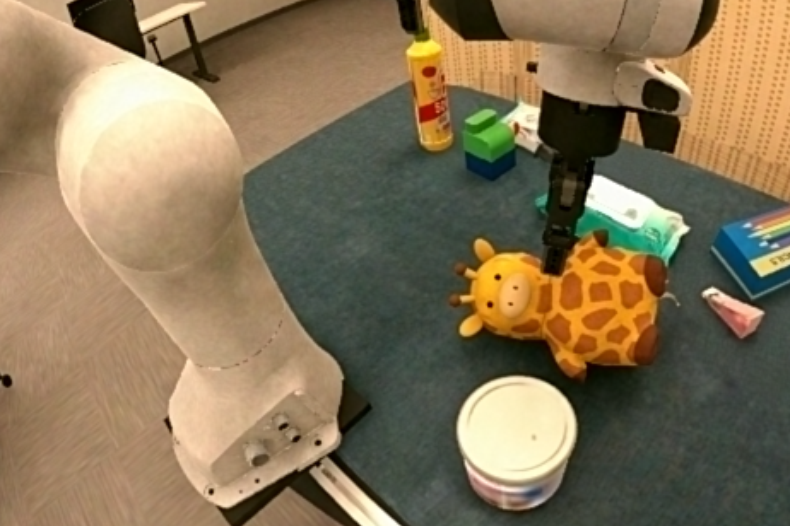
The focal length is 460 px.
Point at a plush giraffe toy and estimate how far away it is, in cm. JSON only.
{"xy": [621, 318], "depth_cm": 41.6}
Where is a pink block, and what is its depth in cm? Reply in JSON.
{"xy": [746, 320], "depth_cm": 45.3}
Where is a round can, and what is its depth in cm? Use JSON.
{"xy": [524, 496], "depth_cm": 32.7}
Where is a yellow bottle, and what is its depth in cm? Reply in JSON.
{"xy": [433, 125], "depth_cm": 81.2}
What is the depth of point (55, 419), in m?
1.14
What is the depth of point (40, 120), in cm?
20.7
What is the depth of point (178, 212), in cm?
18.9
